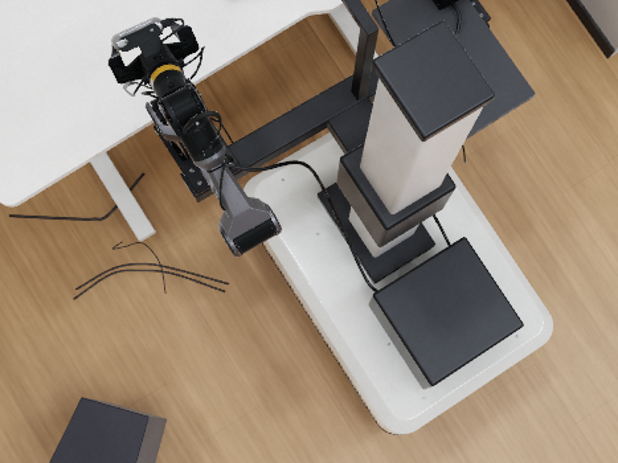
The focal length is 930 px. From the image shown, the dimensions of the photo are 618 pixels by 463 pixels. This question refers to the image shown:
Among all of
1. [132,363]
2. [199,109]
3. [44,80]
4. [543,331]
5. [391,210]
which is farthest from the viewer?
[132,363]

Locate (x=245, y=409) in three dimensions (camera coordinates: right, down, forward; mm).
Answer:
(-174, 494, 2585)

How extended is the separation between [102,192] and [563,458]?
1.52 m

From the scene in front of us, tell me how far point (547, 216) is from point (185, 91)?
4.974 feet

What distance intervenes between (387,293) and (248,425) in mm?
716

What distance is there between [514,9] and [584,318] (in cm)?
98.5

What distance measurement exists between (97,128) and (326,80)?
3.213ft

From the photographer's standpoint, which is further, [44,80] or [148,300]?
[148,300]

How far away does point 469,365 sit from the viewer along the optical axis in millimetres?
2210

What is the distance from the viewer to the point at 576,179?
2740 millimetres

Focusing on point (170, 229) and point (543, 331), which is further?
point (170, 229)

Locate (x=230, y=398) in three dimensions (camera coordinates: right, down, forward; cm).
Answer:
(-21.5, 46.5, 259.2)

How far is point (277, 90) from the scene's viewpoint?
2.79 m

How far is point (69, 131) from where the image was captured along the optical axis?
6.519 ft

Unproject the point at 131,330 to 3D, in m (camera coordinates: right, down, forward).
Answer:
(-0.490, 0.275, 2.632)

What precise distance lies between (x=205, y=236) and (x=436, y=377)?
92.0cm

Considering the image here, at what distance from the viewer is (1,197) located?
195.5 cm

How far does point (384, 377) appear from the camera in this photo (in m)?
2.20

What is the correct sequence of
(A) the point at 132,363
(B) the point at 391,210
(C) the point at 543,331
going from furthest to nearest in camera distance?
(A) the point at 132,363
(C) the point at 543,331
(B) the point at 391,210

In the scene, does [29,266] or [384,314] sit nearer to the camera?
[384,314]

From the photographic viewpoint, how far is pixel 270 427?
257.5cm

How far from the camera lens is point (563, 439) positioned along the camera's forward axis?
257.0 cm

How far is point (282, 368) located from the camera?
2611mm
